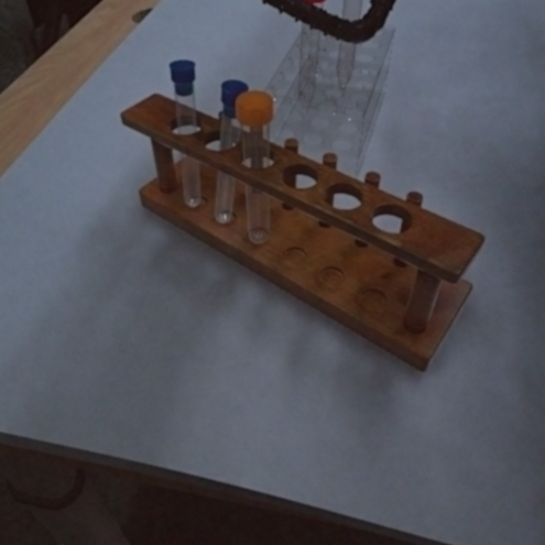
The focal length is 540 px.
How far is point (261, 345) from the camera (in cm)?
32.8
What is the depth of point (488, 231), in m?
0.40
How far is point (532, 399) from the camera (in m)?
0.30
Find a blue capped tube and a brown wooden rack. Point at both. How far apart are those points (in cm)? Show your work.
Blue capped tube: pixel (222, 193), depth: about 36.1 cm
Brown wooden rack: pixel (355, 284), depth: about 34.2 cm
Gap across the image: about 10.4 cm
Depth gap = 36.1 - 34.2 = 1.9 cm
Distance = sqrt(gap across the image^2 + depth gap^2) = sqrt(10.4^2 + 1.9^2) = 10.6 cm
